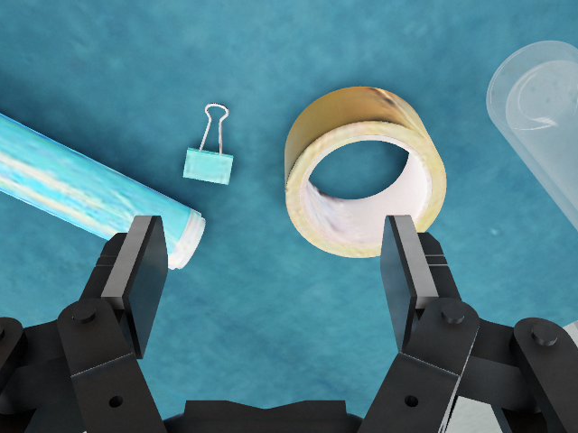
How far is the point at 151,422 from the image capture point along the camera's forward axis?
0.308 feet

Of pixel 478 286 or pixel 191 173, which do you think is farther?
pixel 478 286

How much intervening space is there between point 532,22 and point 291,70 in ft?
0.500

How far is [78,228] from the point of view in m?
0.420

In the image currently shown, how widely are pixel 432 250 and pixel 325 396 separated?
42.3 cm

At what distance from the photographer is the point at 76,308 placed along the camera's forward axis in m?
0.122

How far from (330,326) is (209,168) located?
0.191 metres

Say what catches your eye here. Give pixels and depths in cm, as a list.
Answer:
- tape roll (330, 121): 32.6 cm
- teal binder clip (209, 166): 38.0 cm

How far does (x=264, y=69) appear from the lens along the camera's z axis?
352 millimetres

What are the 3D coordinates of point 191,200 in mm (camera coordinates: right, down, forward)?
(-73, -12, 407)

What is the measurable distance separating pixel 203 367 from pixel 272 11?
0.330 metres

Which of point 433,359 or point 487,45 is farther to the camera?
point 487,45

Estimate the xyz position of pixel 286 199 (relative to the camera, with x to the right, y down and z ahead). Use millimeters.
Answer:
(-1, -11, 342)

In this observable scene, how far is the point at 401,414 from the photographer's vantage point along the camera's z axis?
0.095 meters

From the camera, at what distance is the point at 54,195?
35.0cm

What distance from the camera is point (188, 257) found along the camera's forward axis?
383mm

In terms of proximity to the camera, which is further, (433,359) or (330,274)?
(330,274)

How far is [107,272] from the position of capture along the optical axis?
0.142 m
